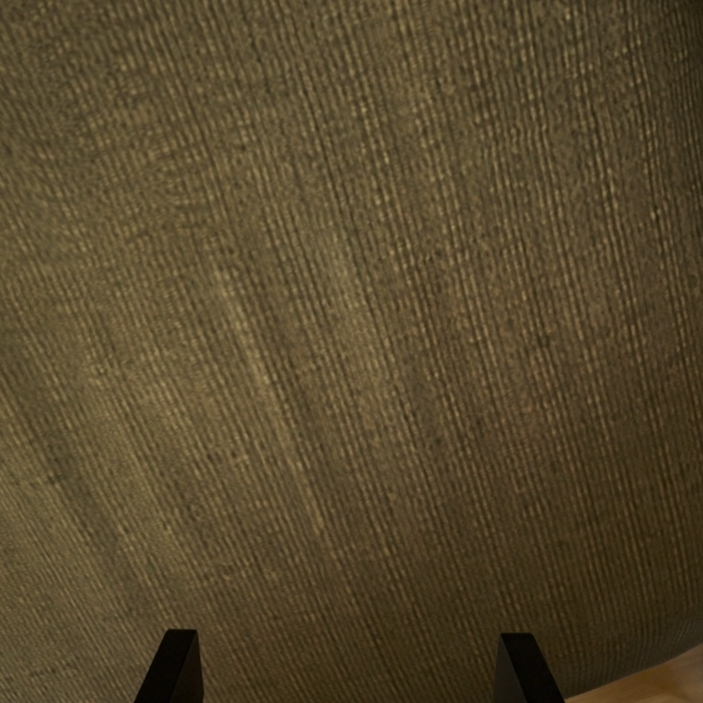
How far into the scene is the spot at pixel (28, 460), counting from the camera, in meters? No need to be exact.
Roughly 0.22 m.

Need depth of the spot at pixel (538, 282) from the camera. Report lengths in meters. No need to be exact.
The depth is 0.20 m.

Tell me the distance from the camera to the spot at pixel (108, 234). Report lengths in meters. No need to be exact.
I'd say 0.19 m.

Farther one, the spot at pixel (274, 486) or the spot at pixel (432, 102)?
It's the spot at pixel (274, 486).

